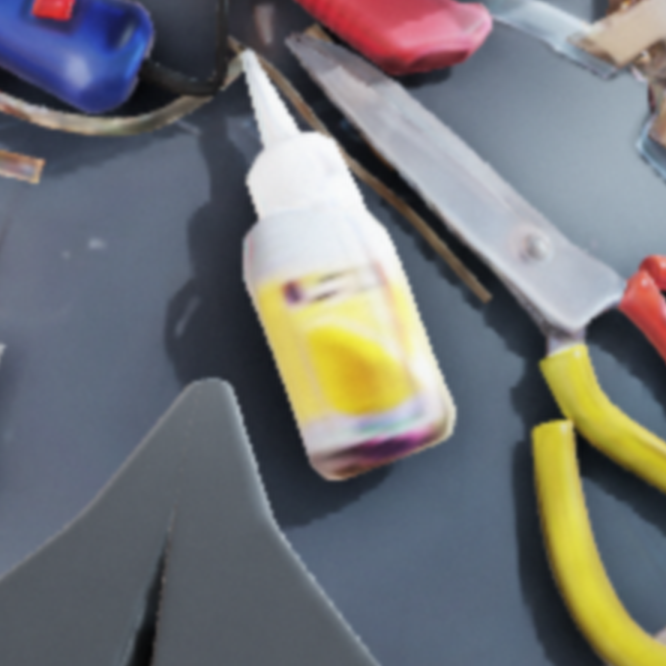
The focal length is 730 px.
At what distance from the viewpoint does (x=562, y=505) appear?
169 mm

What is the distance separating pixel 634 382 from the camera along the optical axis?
0.645ft

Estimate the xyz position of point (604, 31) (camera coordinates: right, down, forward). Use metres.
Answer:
(0.098, -0.102, 0.229)

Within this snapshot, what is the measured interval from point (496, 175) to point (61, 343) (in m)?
0.124

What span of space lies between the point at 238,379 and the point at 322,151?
56mm

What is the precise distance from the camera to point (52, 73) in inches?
6.21

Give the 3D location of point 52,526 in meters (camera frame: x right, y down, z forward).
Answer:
(-0.059, 0.044, 0.147)

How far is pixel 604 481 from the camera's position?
18.5cm

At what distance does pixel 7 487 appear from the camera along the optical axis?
0.146 meters

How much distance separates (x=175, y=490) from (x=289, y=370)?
0.095 metres

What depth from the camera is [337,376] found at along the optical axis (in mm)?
149

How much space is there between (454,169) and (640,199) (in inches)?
2.82

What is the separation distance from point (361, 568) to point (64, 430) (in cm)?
7.3

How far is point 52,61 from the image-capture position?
0.156 m

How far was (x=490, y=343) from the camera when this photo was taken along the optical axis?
0.616ft

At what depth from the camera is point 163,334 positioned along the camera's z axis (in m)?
0.166

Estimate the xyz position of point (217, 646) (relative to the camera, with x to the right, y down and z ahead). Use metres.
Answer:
(-0.006, 0.019, 0.040)
